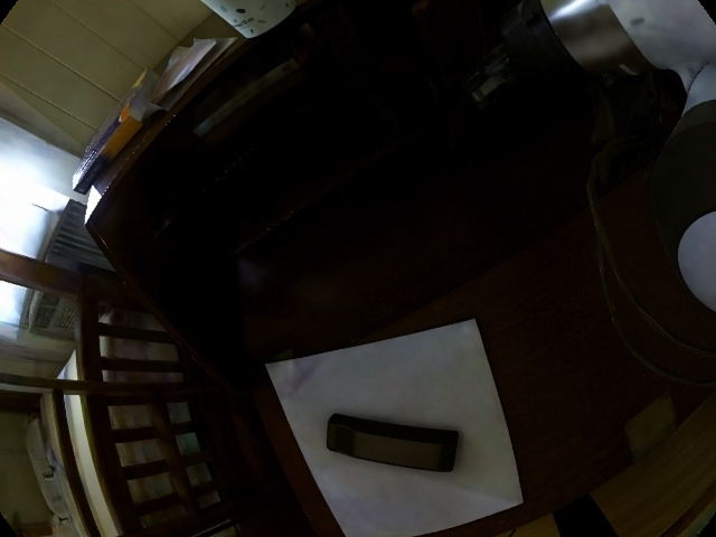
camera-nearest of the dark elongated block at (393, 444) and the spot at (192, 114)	The dark elongated block at (393, 444).
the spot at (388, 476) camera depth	0.32 meters.
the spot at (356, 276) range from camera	0.39 meters.
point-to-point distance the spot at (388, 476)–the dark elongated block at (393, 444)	0.06 meters.
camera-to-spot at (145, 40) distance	0.31 meters.
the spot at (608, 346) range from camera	0.26 meters.
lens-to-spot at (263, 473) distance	0.78 meters.
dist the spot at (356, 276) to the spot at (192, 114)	0.43 meters.
